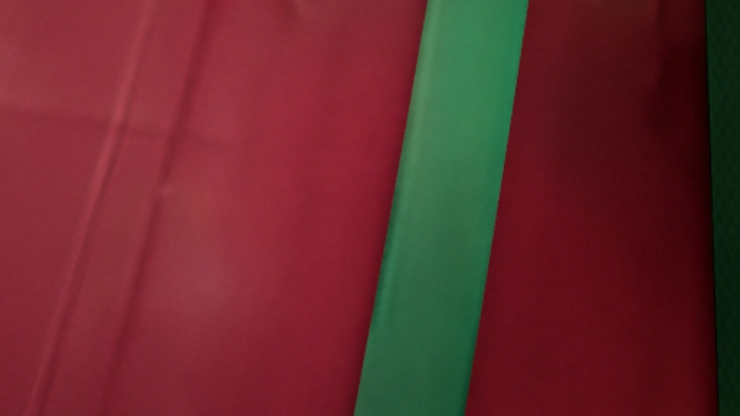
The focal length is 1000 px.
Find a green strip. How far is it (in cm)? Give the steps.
Location: (438, 138)
Opposite edges: (401, 149), (503, 166)
Apparent size = sqrt((503 - 401)^2 + (166 - 149)^2) = 103 px
Real size: about 1.7 cm
Depth = focal length * real size / apparent size = 1000 * 1.7 / 103 = 16.5 cm
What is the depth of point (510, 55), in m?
0.170
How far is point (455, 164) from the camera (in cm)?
16.4
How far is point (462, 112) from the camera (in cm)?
16.7
